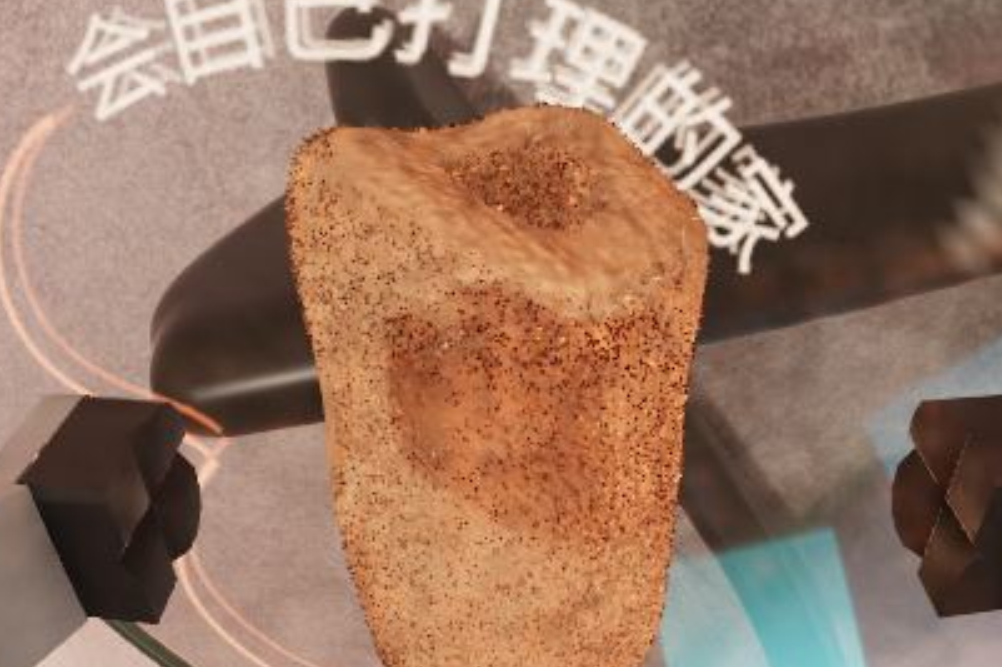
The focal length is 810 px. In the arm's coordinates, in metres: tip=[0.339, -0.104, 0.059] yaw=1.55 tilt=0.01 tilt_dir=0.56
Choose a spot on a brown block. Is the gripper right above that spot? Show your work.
Brown block: at (503, 241)
Spot straight below the gripper: (534, 156)
Offset right in the picture: about -0.006 m
Offset up in the picture: about -0.008 m
Picture right, in the arm's axes = (cos(yaw), sin(yaw)) = (cos(1.55), sin(1.55)) = (0.021, 1.000)
Picture up, in the arm's axes = (-sin(yaw), cos(yaw)) = (-1.000, 0.021)
Move = offset right * picture right + offset up * picture up = -0.006 * (0.021, 1.000) + (-0.008) * (-1.000, 0.021) = (0.008, -0.006) m
Goal = tip + move = (0.339, -0.104) + (0.008, -0.006) = (0.347, -0.110) m
Length of the move = sqrt(0.008^2 + (-0.006)^2) = 0.010 m
Lined up (within 0.02 m)? 0.010 < 0.02, so yes
